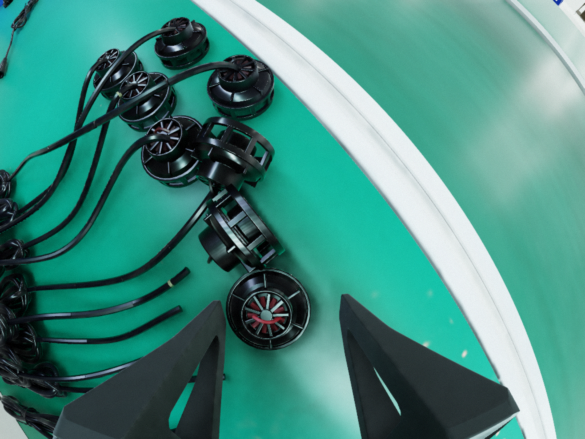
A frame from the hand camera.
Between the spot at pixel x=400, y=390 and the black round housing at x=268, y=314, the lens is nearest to the spot at pixel x=400, y=390.
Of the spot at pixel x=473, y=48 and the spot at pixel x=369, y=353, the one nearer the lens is the spot at pixel x=369, y=353.
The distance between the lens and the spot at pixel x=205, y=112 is 14 cm.
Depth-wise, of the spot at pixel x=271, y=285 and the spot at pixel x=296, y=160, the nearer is the spot at pixel x=271, y=285.
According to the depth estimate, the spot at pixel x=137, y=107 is 12 cm from the camera.
